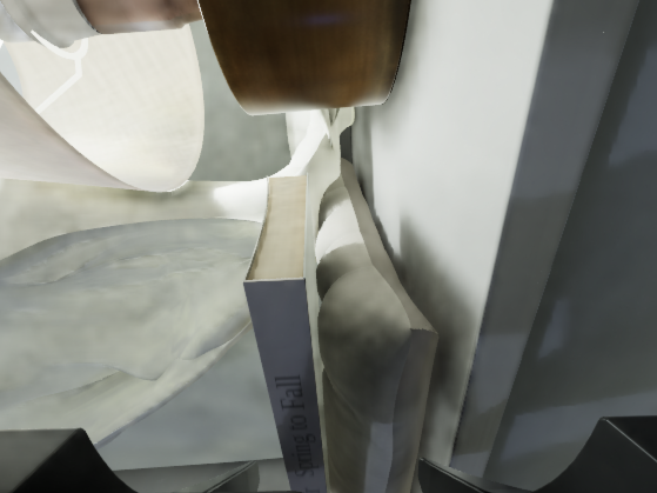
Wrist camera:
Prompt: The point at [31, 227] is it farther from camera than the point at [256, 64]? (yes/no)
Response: Yes.

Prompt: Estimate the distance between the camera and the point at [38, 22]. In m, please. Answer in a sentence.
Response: The depth of the point at [38, 22] is 0.196 metres.

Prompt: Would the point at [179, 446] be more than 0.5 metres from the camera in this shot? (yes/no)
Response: Yes.

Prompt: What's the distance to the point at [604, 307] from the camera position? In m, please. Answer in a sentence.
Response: From the viewpoint of this photo, the point at [604, 307] is 0.122 metres away.

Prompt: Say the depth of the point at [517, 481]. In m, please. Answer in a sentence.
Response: The point at [517, 481] sits 0.182 metres from the camera.

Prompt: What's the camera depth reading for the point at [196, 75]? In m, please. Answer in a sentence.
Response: From where the picture was taken, the point at [196, 75] is about 0.341 metres away.

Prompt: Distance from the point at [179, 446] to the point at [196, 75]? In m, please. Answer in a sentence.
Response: The Euclidean distance from the point at [196, 75] to the point at [179, 446] measures 1.011 metres.

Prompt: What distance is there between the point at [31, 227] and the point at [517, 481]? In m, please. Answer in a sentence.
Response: As the crow flies, the point at [31, 227] to the point at [517, 481] is 0.456 metres.

